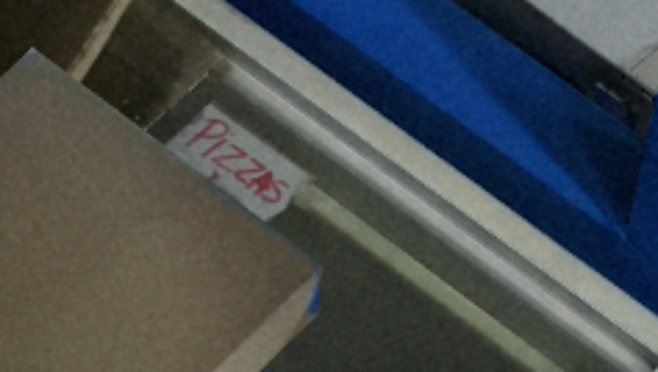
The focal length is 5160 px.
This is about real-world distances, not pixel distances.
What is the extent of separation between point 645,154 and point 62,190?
47.6 cm

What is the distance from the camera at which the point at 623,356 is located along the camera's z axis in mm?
4280

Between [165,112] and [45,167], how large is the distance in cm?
29.9

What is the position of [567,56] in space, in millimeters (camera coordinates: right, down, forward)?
(207, -112, 4458)

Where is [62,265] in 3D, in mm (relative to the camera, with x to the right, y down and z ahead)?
(-211, 63, 4085)

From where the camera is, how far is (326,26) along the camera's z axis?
14.461 ft

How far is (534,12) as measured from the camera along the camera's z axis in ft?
14.622

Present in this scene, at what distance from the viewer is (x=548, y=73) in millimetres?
4392

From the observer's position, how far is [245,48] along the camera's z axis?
4.433m

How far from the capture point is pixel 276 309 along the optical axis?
405.8 centimetres

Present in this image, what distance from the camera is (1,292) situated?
407.1 centimetres

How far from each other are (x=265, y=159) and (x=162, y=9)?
0.581ft

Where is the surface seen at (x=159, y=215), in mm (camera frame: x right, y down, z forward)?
(-135, 23, 4109)

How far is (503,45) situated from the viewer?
14.463 ft

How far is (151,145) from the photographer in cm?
414.5
